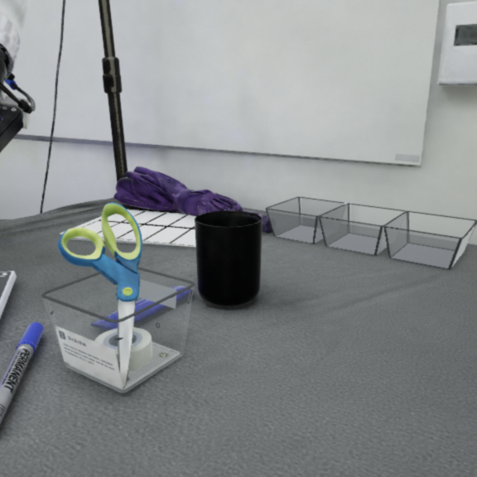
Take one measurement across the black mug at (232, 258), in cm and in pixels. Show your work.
Actual size: about 7.8 cm
Edges: (196, 258), (260, 258)
Apparent size = 260 - 196 = 64 px
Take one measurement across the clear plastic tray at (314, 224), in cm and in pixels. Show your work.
Actual size: about 32.7 cm
Edges: (268, 218), (466, 245)
Apparent size = sqrt((466 - 268)^2 + (245 - 218)^2) = 200 px
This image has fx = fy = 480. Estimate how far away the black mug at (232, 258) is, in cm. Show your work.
Depth = focal length * actual size / apparent size = 480 * 7.8 / 64 = 58.5 cm
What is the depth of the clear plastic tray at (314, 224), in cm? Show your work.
Depth = focal length * actual size / apparent size = 480 * 32.7 / 200 = 78.5 cm
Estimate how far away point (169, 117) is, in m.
1.172
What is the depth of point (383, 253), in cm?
78.9
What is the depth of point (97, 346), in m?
0.400
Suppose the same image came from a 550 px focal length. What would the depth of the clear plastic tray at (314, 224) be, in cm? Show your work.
Depth = focal length * actual size / apparent size = 550 * 32.7 / 200 = 89.9 cm
